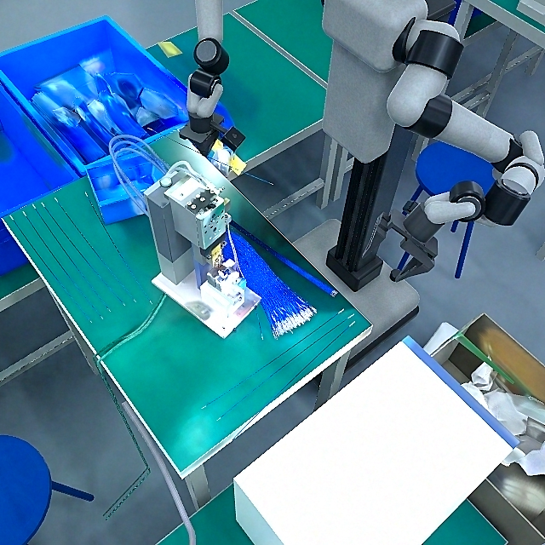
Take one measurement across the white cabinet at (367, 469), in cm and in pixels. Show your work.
Actual span ≈ 27.0 cm
Edges: (318, 409), (425, 539)
Span in the image = √((425 − 318)² + (539 − 409)²) = 168 px
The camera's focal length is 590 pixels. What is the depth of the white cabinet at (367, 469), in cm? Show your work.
Distance from the camera = focal length × actual span / span in the image = 590 × 27.0 / 168 = 94.8 cm
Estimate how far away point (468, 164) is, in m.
2.019
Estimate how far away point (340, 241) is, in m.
1.934
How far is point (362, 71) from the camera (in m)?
1.245
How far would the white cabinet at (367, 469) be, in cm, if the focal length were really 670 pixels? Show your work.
Distance from the camera = focal length × actual span / span in the image = 670 × 27.0 / 168 = 107.7 cm
